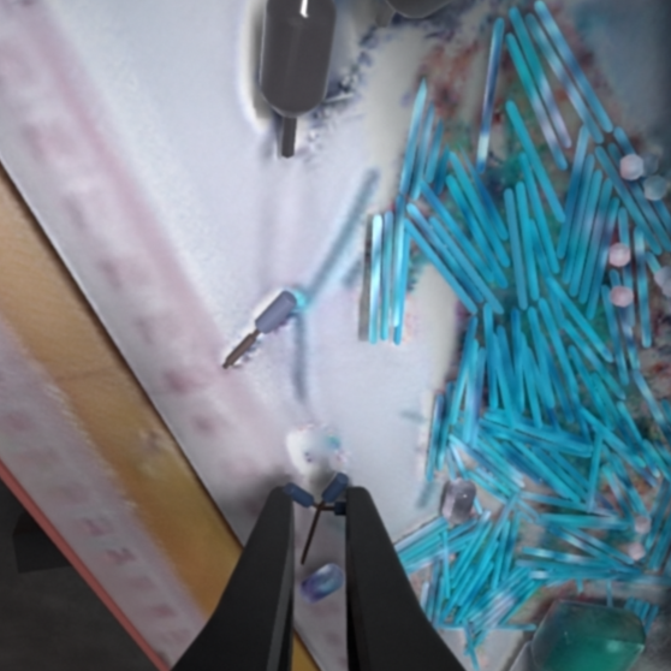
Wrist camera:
depth of the spot at pixel (x=324, y=615) relative to the beaded wire seen at (x=298, y=493), how much more
Round it.
Answer:
4 cm
How far does the camera sit from the spot at pixel (x=636, y=511)? Round it.
Answer:
14 cm
How long would a straight line from the spot at pixel (x=427, y=538) to the spot at pixel (x=606, y=345) be? Round it.
Answer:
5 cm
Is distance camera to the spot at pixel (x=432, y=328) smaller than 7 cm? Yes or no?
Answer:
no
The spot at pixel (x=427, y=538): more than 20 cm from the lens or not? Yes or no?
Answer:
no
